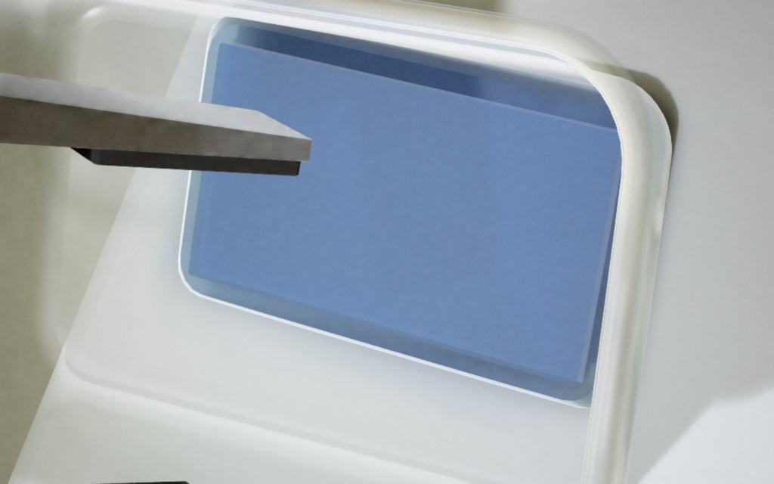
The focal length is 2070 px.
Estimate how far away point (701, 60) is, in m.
0.411
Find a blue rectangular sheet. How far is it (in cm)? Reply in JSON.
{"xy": [390, 207], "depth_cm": 43.4}
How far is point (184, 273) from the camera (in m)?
0.466
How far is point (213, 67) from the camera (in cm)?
45.6
